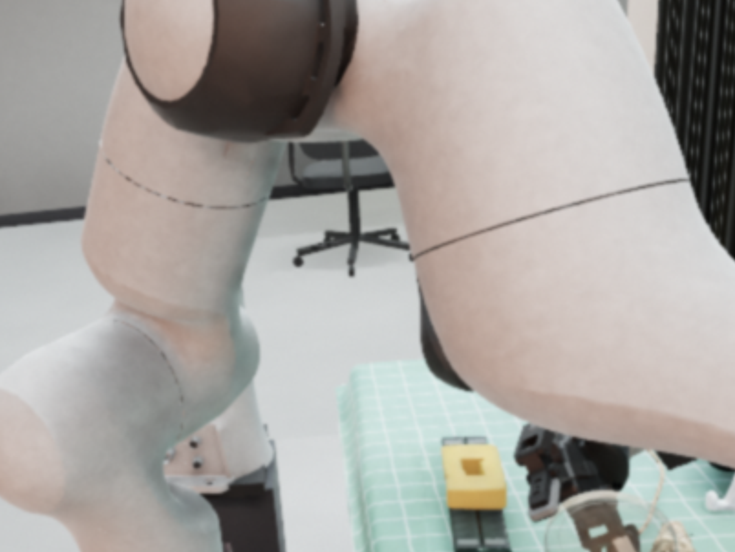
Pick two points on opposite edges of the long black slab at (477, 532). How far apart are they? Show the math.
Real span ≈ 6.1 cm
Edges: (452, 532), (507, 532)
Apparent span = 507 − 452 = 55 px
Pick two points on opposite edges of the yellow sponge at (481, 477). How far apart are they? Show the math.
Real span ≈ 6.8 cm
Edges: (444, 477), (504, 477)
Apparent span = 504 − 444 = 60 px
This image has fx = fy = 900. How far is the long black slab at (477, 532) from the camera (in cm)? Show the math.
Depth = focal length × real span ÷ apparent span = 900 × 6.1 ÷ 55 = 99.8 cm
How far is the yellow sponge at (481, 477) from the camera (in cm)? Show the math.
Depth = focal length × real span ÷ apparent span = 900 × 6.8 ÷ 60 = 102.0 cm
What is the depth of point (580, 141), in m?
0.316
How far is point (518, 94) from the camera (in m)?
0.321
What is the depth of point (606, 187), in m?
0.315
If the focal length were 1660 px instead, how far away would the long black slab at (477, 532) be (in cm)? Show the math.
Depth = focal length × real span ÷ apparent span = 1660 × 6.1 ÷ 55 = 184.1 cm
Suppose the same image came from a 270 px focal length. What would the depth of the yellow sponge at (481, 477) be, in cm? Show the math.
Depth = focal length × real span ÷ apparent span = 270 × 6.8 ÷ 60 = 30.6 cm
